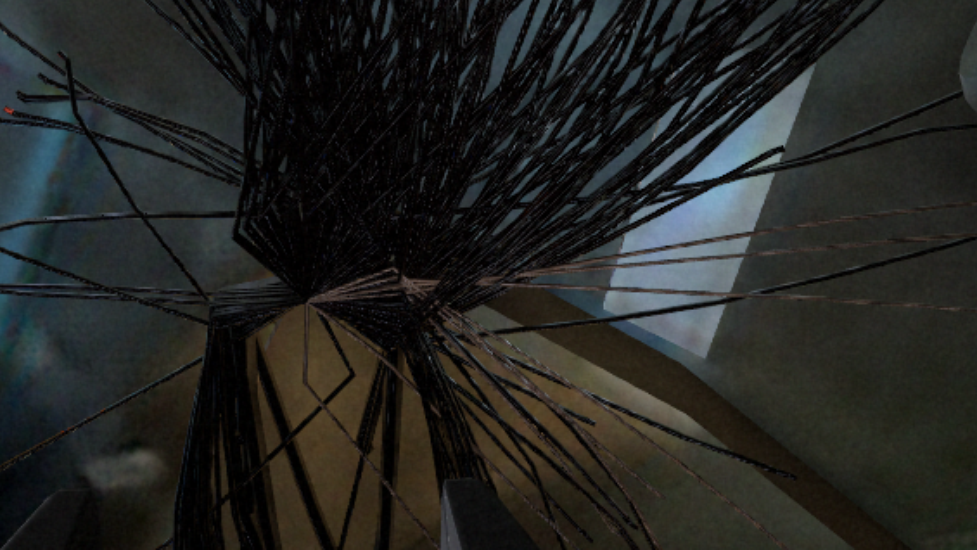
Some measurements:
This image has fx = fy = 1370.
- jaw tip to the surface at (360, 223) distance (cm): 5
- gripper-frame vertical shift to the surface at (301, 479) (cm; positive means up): -5
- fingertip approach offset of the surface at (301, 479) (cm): 6
